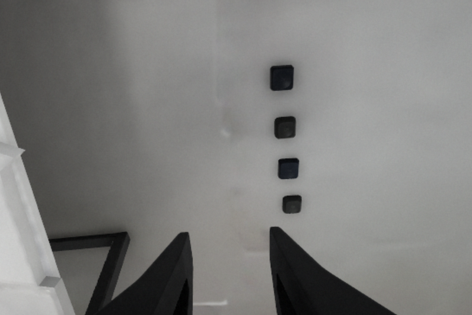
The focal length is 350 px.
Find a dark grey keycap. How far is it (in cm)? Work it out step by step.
Position in the image: (290, 124)
Edge pixels: (274, 127), (295, 127)
Apparent size = 295 - 274 = 21 px
Actual size: about 1.7 cm
Distance = focal length * actual size / apparent size = 350 * 1.7 / 21 = 28.3 cm
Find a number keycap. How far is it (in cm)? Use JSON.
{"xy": [283, 169], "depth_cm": 30.2}
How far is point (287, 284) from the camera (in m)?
0.085
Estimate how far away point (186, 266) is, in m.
0.101
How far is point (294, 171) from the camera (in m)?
0.303
